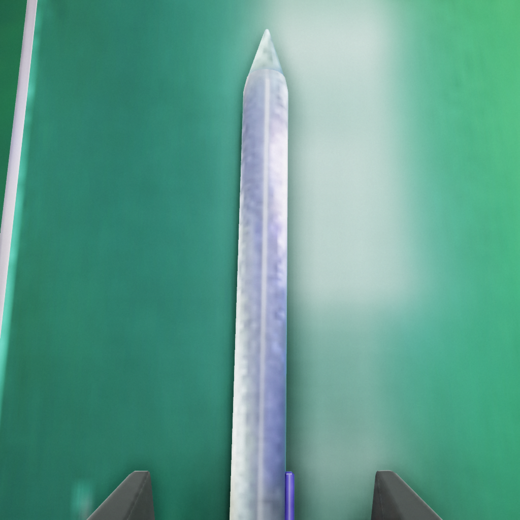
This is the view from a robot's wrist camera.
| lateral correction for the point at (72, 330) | left |
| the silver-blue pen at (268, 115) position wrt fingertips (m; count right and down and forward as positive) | (0.00, -0.06, 0.05) |
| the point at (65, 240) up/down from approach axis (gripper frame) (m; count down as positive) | -0.03 |
